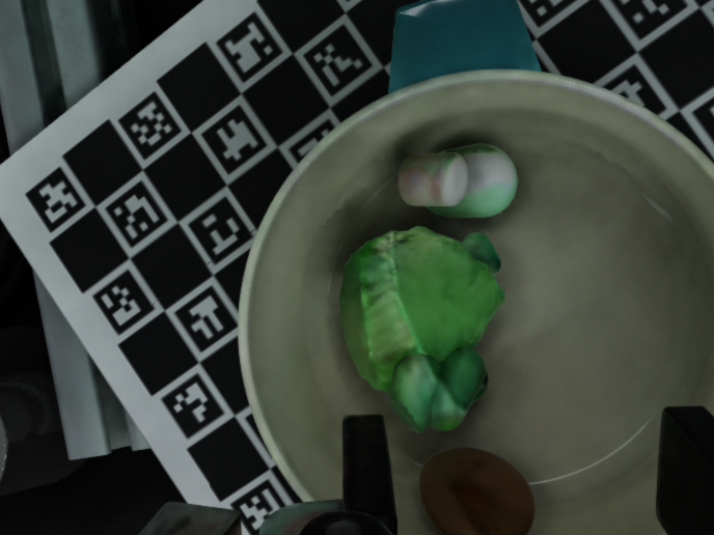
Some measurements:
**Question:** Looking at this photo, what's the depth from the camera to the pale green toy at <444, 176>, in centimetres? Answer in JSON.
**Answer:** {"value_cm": 25.0}

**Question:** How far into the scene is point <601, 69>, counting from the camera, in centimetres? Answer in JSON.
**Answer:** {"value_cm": 27.3}

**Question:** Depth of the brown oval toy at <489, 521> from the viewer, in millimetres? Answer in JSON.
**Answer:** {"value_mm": 246}

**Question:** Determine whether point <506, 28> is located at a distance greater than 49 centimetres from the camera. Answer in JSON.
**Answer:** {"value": false}

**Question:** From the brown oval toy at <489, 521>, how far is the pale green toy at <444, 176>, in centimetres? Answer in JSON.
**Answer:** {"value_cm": 9.0}

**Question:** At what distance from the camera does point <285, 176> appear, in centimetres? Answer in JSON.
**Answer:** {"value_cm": 29.3}

